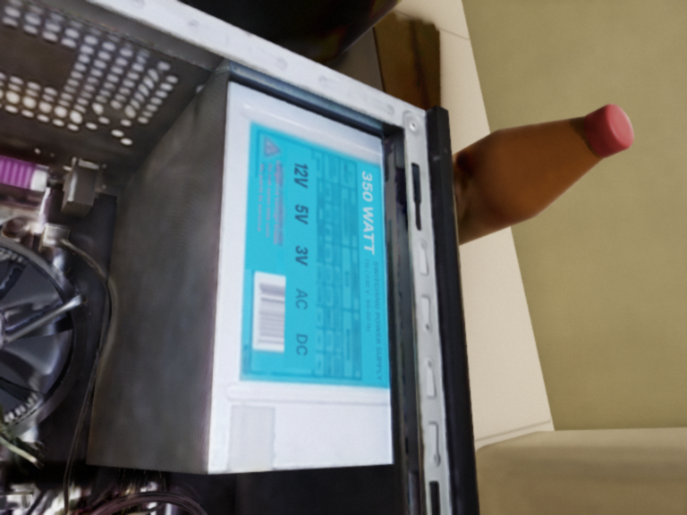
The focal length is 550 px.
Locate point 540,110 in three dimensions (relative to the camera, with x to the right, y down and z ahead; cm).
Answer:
(19.6, -14.6, 54.3)

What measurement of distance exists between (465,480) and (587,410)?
0.36 meters

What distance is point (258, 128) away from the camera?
0.20 metres

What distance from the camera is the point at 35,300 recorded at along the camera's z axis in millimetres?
240

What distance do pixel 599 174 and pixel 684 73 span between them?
100 millimetres

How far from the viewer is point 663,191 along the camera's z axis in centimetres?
44.9

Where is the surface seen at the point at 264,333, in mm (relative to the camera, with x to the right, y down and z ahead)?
(-26, 25, 179)

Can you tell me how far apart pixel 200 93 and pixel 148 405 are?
12.5 centimetres

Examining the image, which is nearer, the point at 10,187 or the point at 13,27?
the point at 13,27

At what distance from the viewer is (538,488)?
395 mm

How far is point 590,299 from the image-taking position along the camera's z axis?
1.627ft

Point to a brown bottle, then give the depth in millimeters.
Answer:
[513,166], 361 millimeters

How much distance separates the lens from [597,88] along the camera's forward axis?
1.631 ft

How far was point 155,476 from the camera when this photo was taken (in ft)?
0.97

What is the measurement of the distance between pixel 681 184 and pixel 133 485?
443mm

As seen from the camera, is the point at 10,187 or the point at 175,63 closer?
the point at 175,63

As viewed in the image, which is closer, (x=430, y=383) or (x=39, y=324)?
(x=430, y=383)

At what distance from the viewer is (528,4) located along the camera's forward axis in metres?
0.56
